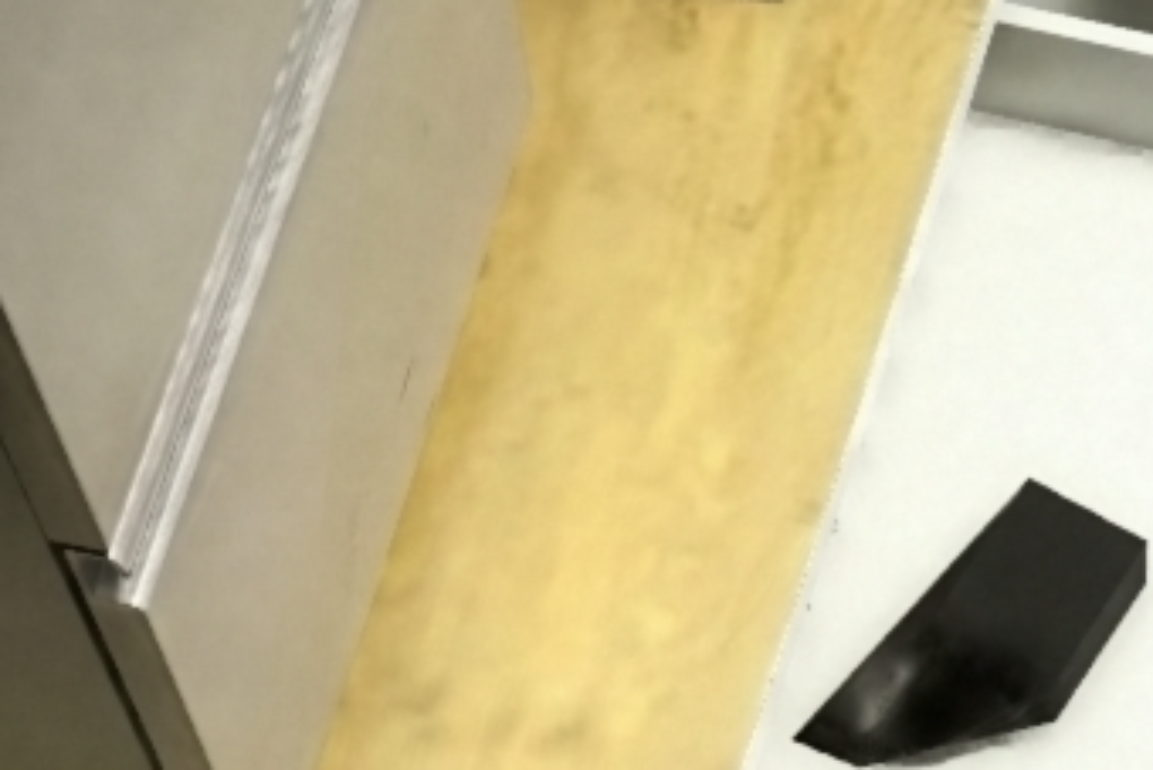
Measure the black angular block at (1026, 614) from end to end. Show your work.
True size ≈ 14.0 cm
Edges: (895, 759), (1110, 522)
Apparent size = √((1110 − 895)² + (759 − 522)²) = 320 px
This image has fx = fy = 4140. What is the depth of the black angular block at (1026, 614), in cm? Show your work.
Distance from the camera = focal length × true size ÷ apparent size = 4140 × 14.0 ÷ 320 = 181.1 cm
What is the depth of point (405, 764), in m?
1.682
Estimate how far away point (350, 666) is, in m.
1.702
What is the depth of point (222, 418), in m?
1.411
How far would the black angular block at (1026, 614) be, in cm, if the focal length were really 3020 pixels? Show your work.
Distance from the camera = focal length × true size ÷ apparent size = 3020 × 14.0 ÷ 320 = 132.1 cm
